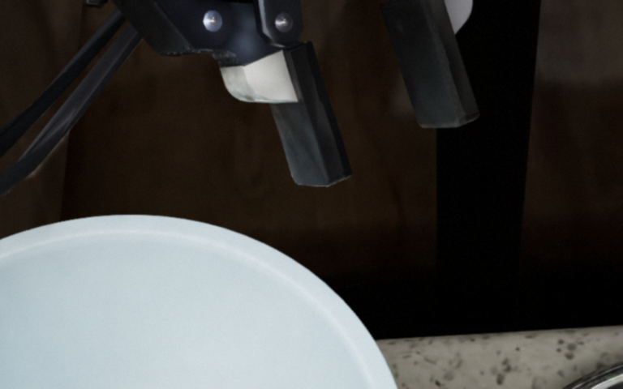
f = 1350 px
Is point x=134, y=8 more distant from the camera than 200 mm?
Yes.
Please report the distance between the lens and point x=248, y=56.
From where the picture was taken, point x=248, y=56 is about 341 mm away.
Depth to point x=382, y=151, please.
The camera depth at point x=382, y=151 is 1664 mm.
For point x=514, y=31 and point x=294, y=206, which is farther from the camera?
Between point x=294, y=206 and point x=514, y=31, the one that lies farther from the camera is point x=294, y=206.
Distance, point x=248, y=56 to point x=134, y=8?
From point x=248, y=56 to point x=134, y=8 it is 31 mm.
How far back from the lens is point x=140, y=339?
Point x=140, y=339 lies at roughly 463 mm from the camera.
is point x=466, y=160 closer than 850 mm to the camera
No.
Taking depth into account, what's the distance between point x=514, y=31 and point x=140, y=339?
In the real scene, point x=514, y=31 and point x=140, y=339 are separated by 654 mm, point to point.
